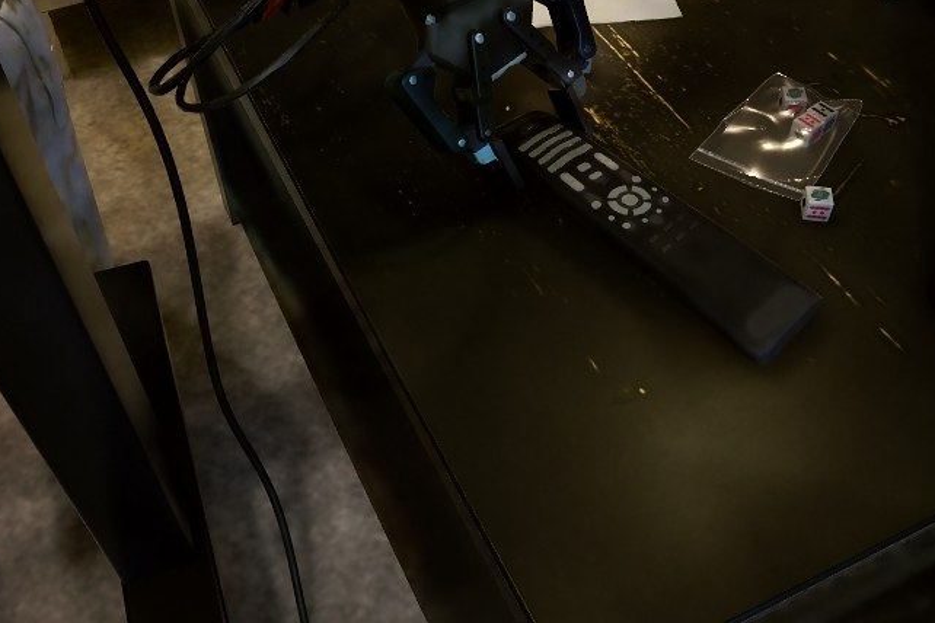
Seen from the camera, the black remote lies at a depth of 55cm.
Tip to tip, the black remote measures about 23cm.
